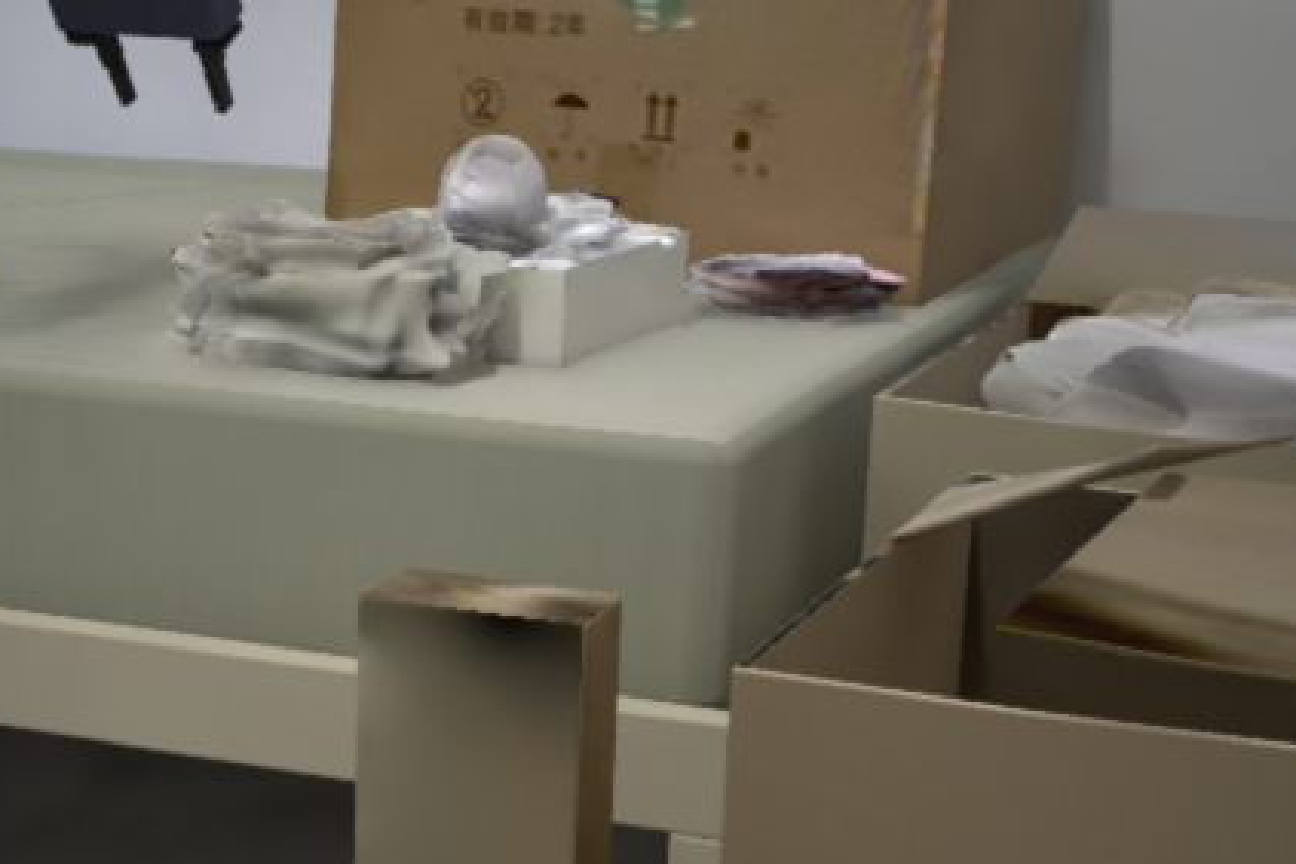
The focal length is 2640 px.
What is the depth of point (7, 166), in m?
2.895
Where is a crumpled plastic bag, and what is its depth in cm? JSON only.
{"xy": [415, 304], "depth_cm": 169.8}
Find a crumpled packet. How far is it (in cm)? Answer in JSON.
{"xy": [816, 298], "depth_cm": 201.9}
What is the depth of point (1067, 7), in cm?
251.3
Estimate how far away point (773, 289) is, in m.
2.033
